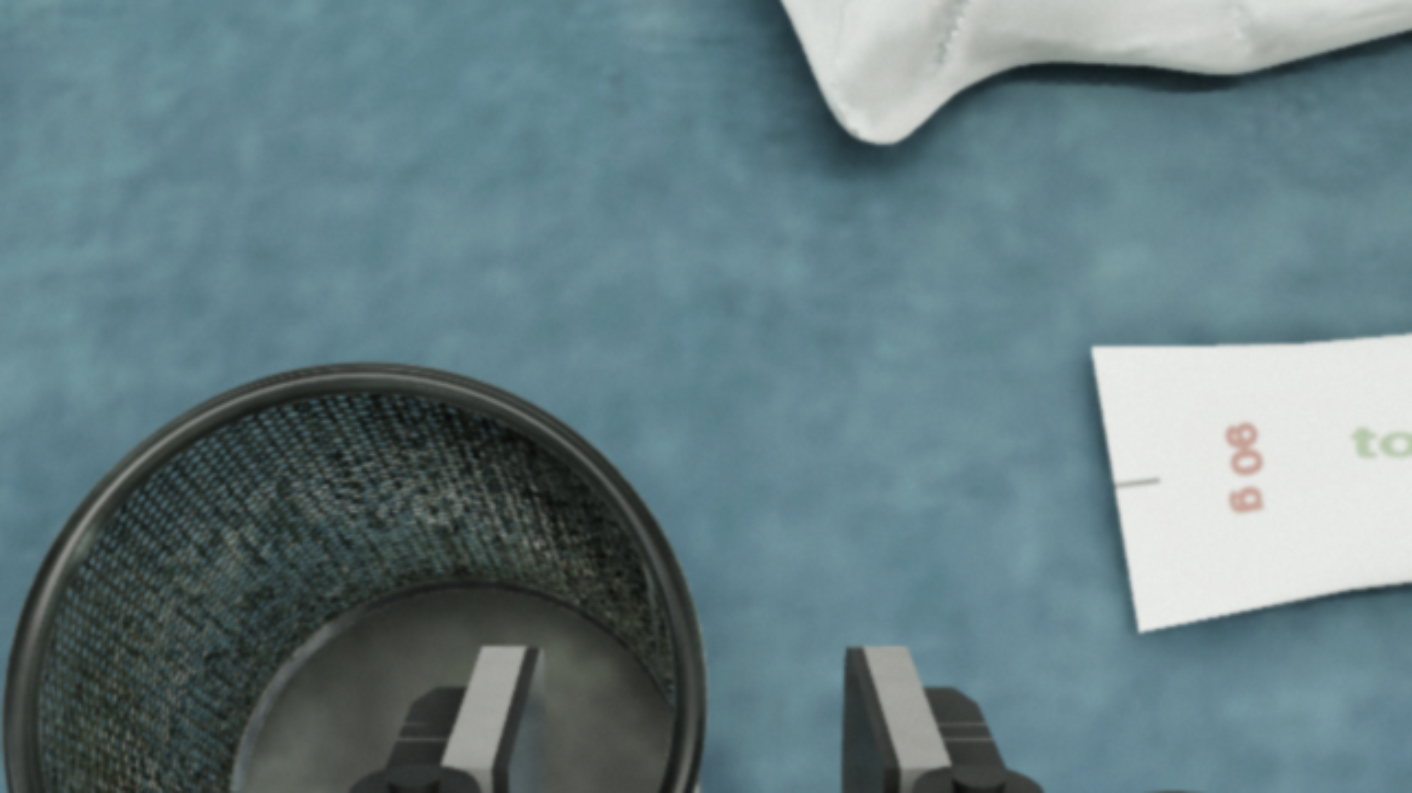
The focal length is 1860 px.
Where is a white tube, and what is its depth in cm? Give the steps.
Location: (1364, 454)
Opposite edges: (1311, 344), (1324, 593)
Apparent span = √((1324 - 1311)² + (593 - 344)²) = 249 px
Actual span ≈ 4.7 cm
Depth = focal length · actual span / apparent span = 1860 · 4.7 / 249 = 35.1 cm
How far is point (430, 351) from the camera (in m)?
0.351
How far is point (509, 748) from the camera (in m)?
0.184
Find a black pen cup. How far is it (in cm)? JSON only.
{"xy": [632, 745], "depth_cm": 32.4}
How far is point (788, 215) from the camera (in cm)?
35.9
